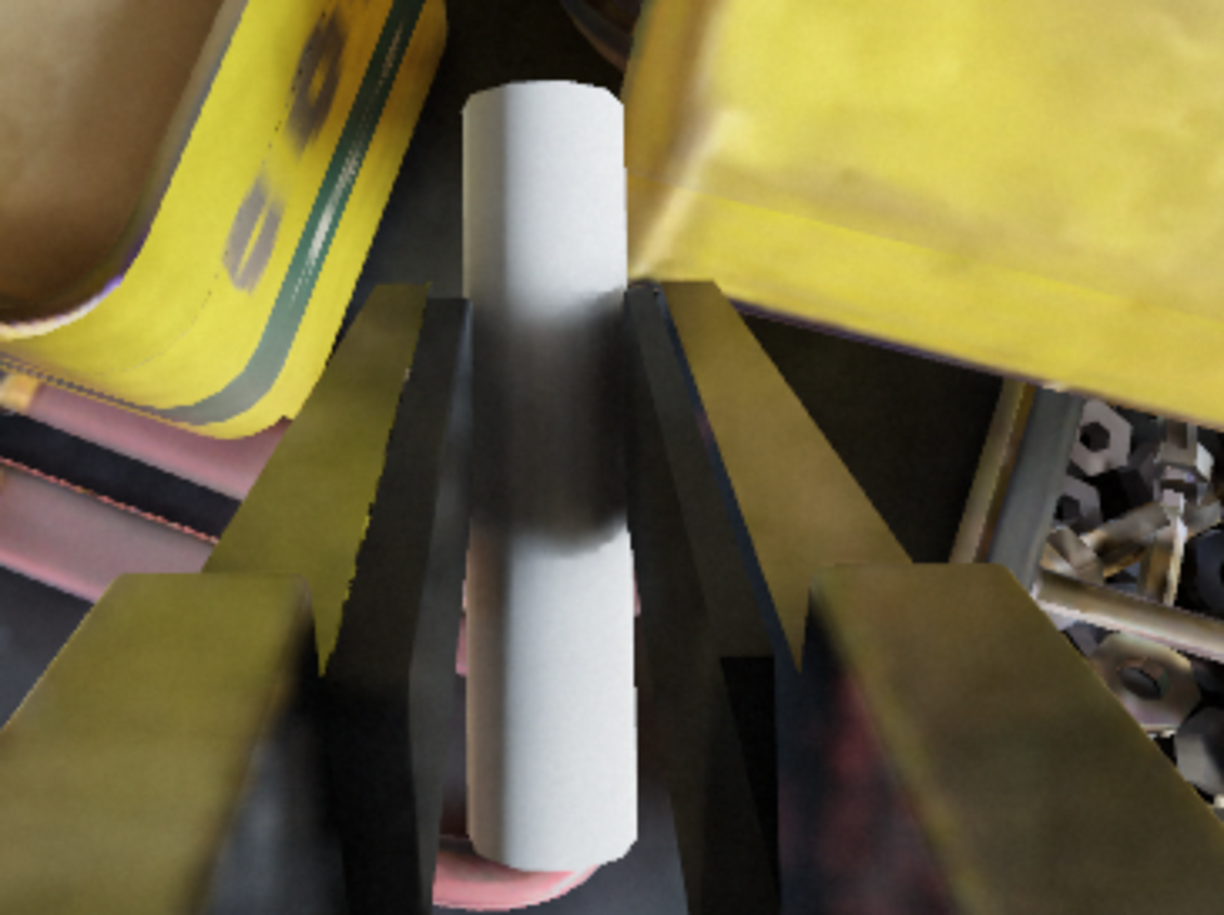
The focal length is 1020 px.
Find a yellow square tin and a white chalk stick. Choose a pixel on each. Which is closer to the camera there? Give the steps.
Yellow square tin: at (313, 169), depth ≈ 18.4 cm
White chalk stick: at (568, 578), depth ≈ 7.0 cm
Depths: 7.0 < 18.4
Answer: white chalk stick
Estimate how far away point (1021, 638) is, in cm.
3.1
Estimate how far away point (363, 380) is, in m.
0.060
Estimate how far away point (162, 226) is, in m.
0.132
